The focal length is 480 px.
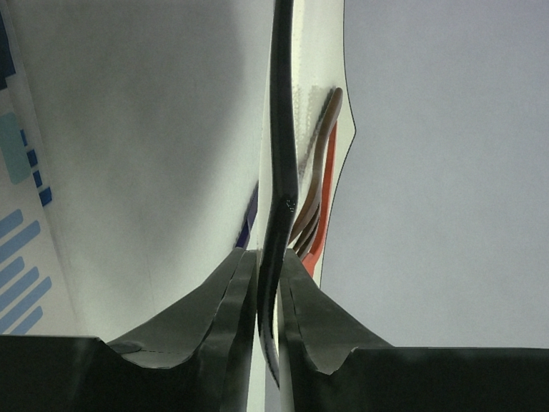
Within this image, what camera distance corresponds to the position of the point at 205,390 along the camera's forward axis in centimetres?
6.9

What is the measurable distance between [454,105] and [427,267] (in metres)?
0.206

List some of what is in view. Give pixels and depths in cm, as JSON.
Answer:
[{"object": "dark brown utensil", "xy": [306, 224], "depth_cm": 18.7}]

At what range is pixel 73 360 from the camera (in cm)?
3.3

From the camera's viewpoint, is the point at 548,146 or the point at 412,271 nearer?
the point at 548,146

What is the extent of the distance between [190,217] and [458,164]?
1.063 feet

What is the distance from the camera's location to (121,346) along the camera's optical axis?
0.073m

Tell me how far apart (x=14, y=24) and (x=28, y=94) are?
0.022 metres

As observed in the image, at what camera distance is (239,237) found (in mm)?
438

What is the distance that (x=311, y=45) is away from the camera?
217 mm

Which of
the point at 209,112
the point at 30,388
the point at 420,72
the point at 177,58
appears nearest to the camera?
the point at 30,388

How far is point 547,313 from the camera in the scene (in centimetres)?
58.0

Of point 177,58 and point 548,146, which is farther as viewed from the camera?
point 548,146

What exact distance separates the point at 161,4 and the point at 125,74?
0.047m

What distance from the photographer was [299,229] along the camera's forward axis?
182 millimetres

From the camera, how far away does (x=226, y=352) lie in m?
0.075

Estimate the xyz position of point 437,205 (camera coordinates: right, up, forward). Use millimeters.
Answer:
(185, 0, 548)

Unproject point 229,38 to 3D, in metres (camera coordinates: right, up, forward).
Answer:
(-0.032, 0.119, 0.342)
